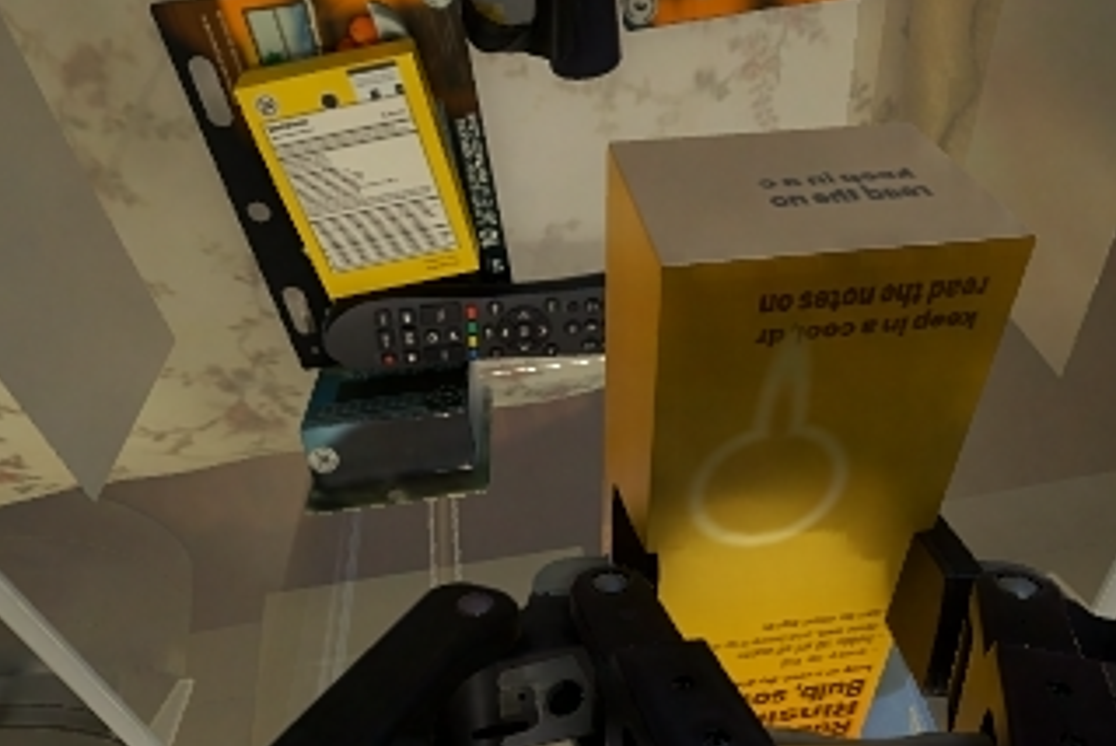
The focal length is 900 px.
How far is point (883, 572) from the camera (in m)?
0.15
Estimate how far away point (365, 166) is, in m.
0.41
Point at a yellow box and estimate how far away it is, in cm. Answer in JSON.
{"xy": [393, 155], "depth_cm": 41.3}
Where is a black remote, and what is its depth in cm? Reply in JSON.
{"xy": [404, 327], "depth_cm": 47.4}
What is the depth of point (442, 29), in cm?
39.7
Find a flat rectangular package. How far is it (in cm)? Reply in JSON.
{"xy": [358, 12], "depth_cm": 38.9}
